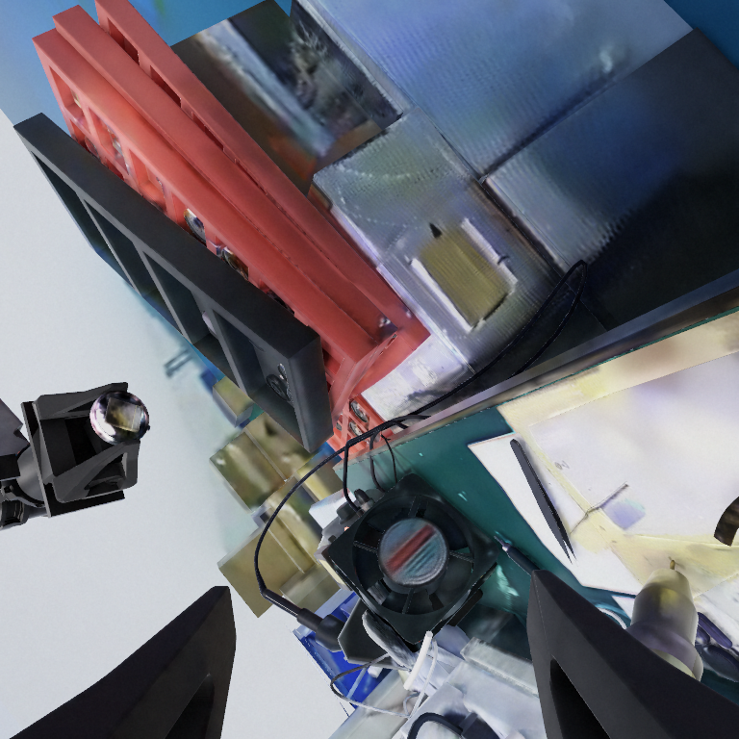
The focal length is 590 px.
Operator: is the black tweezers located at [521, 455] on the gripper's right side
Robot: yep
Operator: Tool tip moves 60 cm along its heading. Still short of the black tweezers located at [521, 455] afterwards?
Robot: nope
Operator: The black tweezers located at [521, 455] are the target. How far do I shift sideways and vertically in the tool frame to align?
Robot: 9.5 cm to the right and 11.8 cm down
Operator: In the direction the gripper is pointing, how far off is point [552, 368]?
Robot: roughly 22.0 cm
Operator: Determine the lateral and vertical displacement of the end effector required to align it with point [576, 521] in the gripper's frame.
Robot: 13.5 cm to the right and 16.5 cm down
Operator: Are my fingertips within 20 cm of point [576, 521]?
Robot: nope
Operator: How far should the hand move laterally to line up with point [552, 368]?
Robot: 9.6 cm to the right
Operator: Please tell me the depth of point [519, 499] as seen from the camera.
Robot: roughly 45.2 cm
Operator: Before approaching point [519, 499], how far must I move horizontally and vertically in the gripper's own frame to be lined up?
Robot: 10.7 cm to the right and 18.0 cm down
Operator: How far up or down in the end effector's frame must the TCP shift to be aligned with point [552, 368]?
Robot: 3.9 cm down
